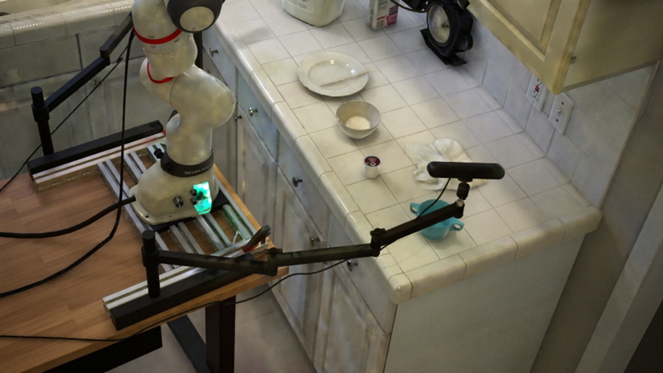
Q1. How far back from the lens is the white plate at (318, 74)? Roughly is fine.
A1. 2.7 m

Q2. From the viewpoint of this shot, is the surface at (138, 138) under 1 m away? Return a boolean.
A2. false

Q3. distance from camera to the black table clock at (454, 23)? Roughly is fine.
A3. 2.7 m

